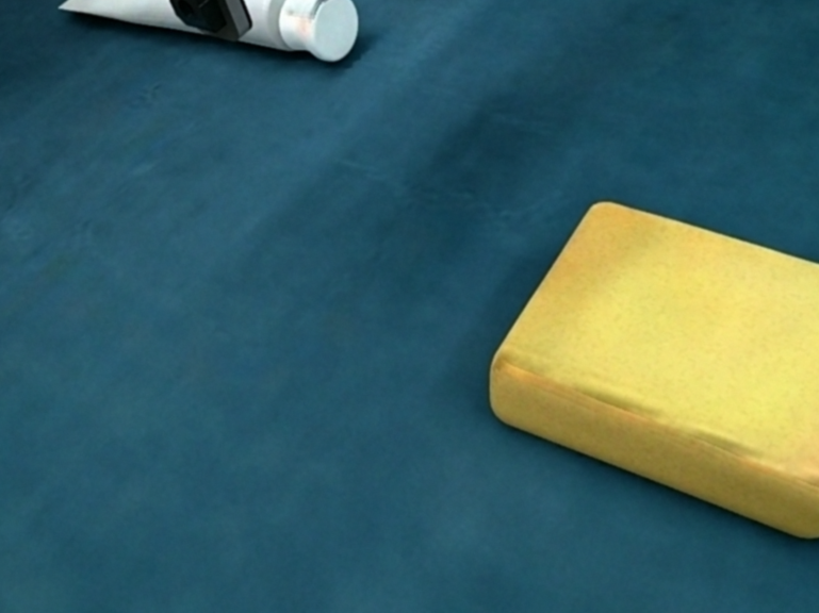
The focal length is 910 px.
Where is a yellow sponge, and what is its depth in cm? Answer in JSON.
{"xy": [669, 386], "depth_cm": 23.3}
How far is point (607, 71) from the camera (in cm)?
37.2
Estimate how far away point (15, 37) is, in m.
0.50
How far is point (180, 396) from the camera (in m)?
0.30
